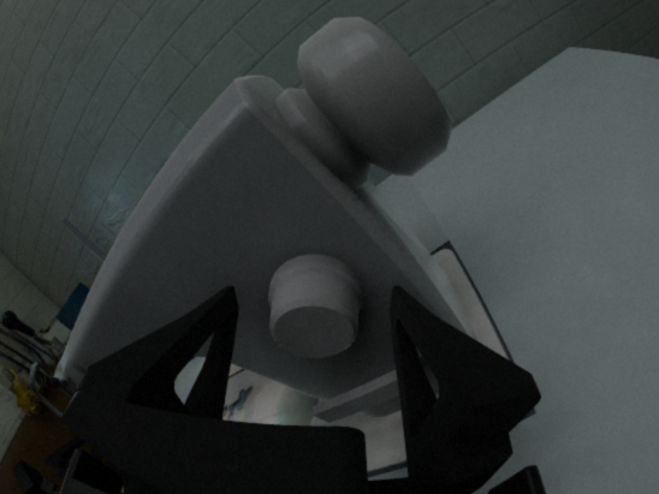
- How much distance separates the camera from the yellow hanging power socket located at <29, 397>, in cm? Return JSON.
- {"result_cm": 43.3}
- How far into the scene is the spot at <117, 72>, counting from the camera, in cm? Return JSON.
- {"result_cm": 38.8}
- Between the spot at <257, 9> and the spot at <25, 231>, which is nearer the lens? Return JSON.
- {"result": "spot at <257, 9>"}
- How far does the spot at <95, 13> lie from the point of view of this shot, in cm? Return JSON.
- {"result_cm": 31.9}
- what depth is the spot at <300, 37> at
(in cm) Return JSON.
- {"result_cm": 38.6}
